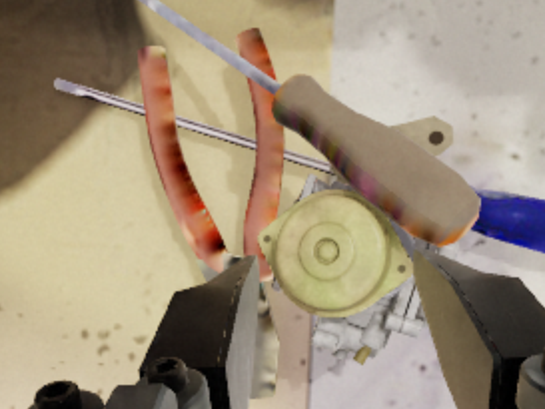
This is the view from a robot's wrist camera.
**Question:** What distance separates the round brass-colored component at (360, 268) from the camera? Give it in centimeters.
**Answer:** The round brass-colored component at (360, 268) is at a depth of 21.7 cm.

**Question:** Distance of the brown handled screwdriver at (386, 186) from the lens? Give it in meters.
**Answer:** The brown handled screwdriver at (386, 186) appears at a camera distance of 0.213 m.

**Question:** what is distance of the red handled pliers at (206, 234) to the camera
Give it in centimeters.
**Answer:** The red handled pliers at (206, 234) has a depth from the camera of 29.2 cm.

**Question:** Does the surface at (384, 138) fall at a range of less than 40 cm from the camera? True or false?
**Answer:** true

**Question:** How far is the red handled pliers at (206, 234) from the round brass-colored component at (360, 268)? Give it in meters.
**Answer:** The distance separating the red handled pliers at (206, 234) and the round brass-colored component at (360, 268) is roughly 0.101 m.

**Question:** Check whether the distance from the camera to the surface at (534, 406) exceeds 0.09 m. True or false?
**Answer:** false

